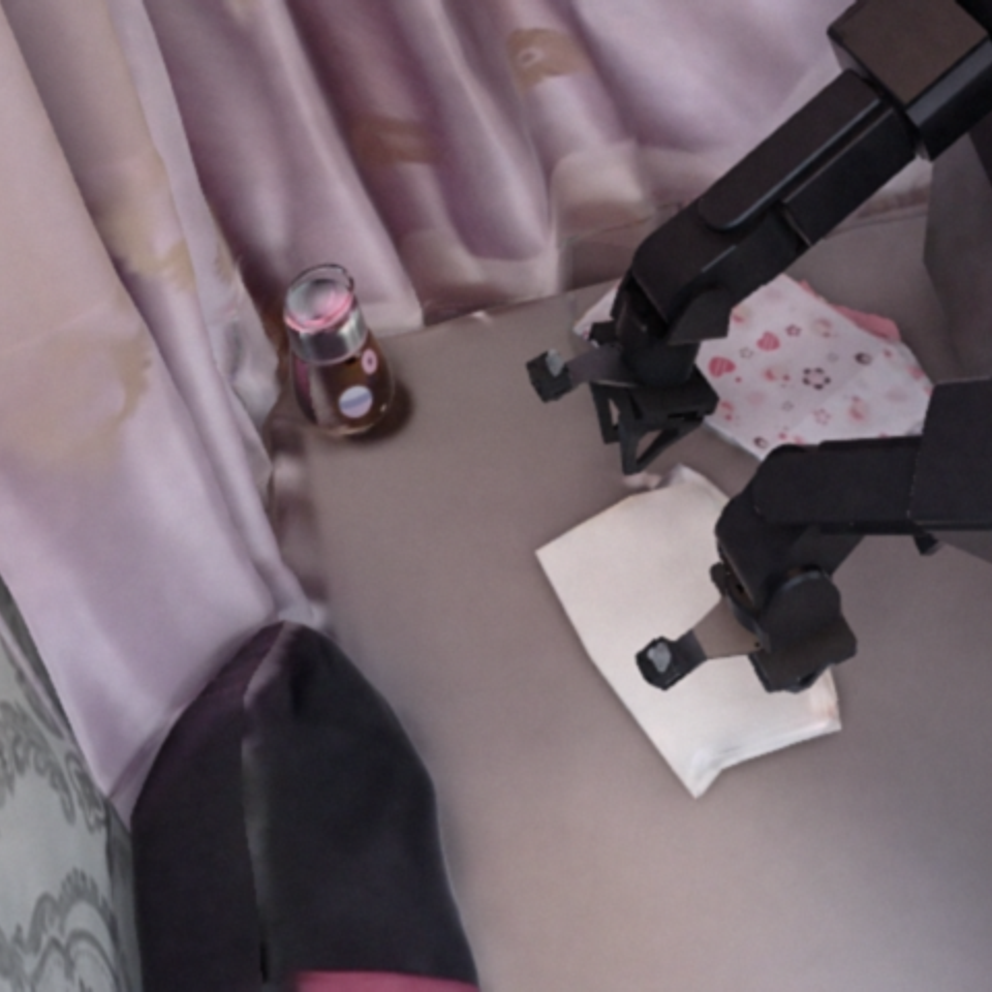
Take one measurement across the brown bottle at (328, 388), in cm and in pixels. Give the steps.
Real size ≈ 8.3 cm
Opposite edges: (295, 398), (390, 370)
Apparent size = √((390 - 295)² + (398 - 370)²) = 99 px
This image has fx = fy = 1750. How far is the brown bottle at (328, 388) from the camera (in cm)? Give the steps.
Distance from the camera = focal length × real size / apparent size = 1750 × 8.3 / 99 = 146.7 cm
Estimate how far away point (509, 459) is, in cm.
147.3
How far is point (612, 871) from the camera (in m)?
1.245
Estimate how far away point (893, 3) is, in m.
1.228
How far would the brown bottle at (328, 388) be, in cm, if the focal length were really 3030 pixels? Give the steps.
Distance from the camera = focal length × real size / apparent size = 3030 × 8.3 / 99 = 254.0 cm
